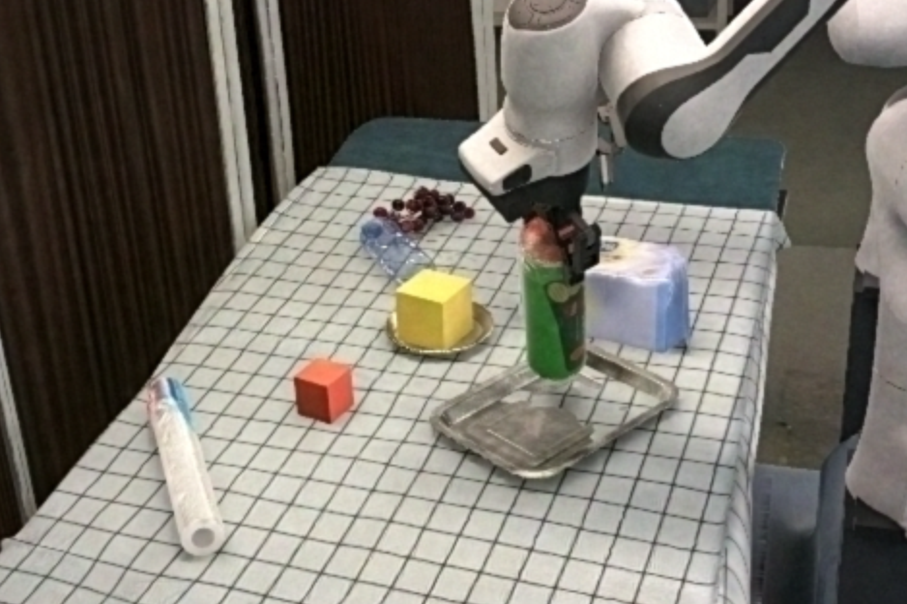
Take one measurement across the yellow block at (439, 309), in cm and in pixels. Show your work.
Real size ≈ 9.5 cm
Opposite edges: (396, 311), (471, 308)
Size in pixels = √((471 - 396)² + (311 - 308)²) = 75 px
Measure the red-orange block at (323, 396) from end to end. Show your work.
Real size ≈ 7.5 cm
Opposite edges: (323, 358), (323, 422)
Size in pixels = 422 - 358 = 64 px
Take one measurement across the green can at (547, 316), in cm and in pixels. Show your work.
Real size ≈ 6.6 cm
Opposite edges: (524, 316), (585, 316)
Size in pixels = 585 - 524 = 61 px
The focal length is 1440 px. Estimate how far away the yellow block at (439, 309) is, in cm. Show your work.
Depth = focal length × real size / size in pixels = 1440 × 9.5 / 75 = 182.4 cm
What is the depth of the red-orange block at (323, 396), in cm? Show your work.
Depth = focal length × real size / size in pixels = 1440 × 7.5 / 64 = 168.8 cm
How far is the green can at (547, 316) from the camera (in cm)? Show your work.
Depth = focal length × real size / size in pixels = 1440 × 6.6 / 61 = 155.8 cm
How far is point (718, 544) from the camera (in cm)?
140.6
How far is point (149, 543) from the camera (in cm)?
147.2
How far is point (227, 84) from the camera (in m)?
2.015
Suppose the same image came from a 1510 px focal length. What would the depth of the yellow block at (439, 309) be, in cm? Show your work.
Depth = focal length × real size / size in pixels = 1510 × 9.5 / 75 = 191.3 cm
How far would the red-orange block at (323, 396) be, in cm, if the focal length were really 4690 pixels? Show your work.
Depth = focal length × real size / size in pixels = 4690 × 7.5 / 64 = 549.6 cm
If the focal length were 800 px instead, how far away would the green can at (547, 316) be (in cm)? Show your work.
Depth = focal length × real size / size in pixels = 800 × 6.6 / 61 = 86.6 cm
